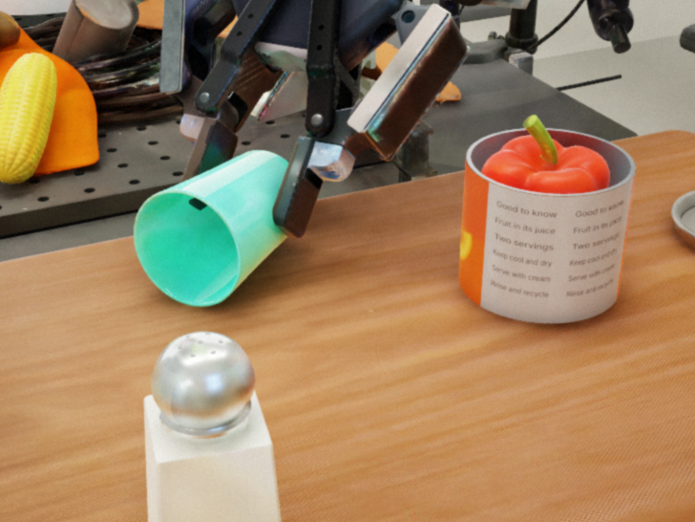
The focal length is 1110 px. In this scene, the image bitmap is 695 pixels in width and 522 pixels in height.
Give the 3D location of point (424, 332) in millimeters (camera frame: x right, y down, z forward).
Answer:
(29, 27, 423)

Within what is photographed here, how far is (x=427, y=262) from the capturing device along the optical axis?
0.470 metres

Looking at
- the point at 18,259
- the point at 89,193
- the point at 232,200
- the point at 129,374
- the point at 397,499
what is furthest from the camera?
the point at 89,193

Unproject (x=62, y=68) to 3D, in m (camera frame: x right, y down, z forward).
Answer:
(-0.173, -0.117, 0.674)

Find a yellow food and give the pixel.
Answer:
(17, 97)

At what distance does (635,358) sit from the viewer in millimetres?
407

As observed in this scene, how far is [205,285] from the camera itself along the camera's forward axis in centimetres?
44.8

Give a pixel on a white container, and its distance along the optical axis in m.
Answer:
(215, 457), 0.270 m

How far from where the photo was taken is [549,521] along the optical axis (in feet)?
1.086

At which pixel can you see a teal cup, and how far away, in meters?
[237, 193], 0.429 meters

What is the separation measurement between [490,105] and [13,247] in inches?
13.39

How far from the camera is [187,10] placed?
1.588 ft

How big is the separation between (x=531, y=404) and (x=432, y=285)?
3.41 inches

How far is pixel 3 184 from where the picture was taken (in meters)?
0.623

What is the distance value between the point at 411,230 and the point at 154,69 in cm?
28.6

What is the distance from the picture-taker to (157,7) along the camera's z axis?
2.549ft

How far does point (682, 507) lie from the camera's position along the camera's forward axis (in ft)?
1.104

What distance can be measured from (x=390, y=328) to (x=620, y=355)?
86 mm

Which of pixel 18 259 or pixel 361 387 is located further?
pixel 18 259

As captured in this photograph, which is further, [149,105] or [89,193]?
[149,105]
